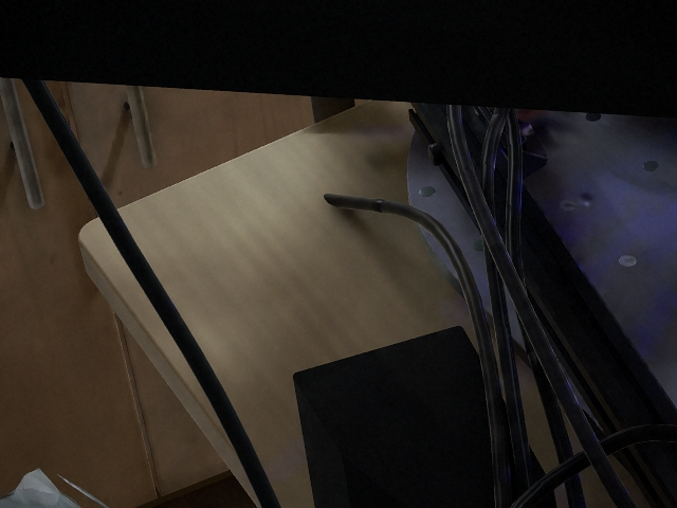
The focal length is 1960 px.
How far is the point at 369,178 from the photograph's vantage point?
0.810 metres

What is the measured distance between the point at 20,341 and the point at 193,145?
8.48 inches

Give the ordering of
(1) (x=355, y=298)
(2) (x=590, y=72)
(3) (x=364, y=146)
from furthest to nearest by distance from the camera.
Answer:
(3) (x=364, y=146)
(1) (x=355, y=298)
(2) (x=590, y=72)

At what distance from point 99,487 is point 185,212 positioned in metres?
0.949

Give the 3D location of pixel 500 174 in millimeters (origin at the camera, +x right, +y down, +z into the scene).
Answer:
(62, -31, 753)

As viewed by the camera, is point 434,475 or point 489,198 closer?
point 434,475

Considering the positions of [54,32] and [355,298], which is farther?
[355,298]

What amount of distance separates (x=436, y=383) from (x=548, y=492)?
69 millimetres

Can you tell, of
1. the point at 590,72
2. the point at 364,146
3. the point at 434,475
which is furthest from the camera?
the point at 364,146

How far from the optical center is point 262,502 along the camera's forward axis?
0.550 metres

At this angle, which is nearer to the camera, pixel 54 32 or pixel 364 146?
pixel 54 32

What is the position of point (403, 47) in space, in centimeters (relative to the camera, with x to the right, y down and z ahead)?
(1.0, -3.1, 29.5)

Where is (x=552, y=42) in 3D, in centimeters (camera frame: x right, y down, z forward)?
(3.2, -3.1, 28.8)

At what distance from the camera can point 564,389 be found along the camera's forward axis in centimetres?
61.4

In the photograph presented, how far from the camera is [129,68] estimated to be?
0.310 metres

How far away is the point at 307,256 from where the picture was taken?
2.551 feet

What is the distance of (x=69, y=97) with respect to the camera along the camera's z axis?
1462mm

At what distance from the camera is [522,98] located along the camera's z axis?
297mm

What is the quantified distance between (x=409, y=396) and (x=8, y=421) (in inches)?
40.32

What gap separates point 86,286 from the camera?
1576 mm

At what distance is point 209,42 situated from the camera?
0.303 m

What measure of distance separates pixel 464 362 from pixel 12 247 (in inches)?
35.90

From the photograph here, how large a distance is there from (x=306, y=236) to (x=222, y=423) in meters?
0.247
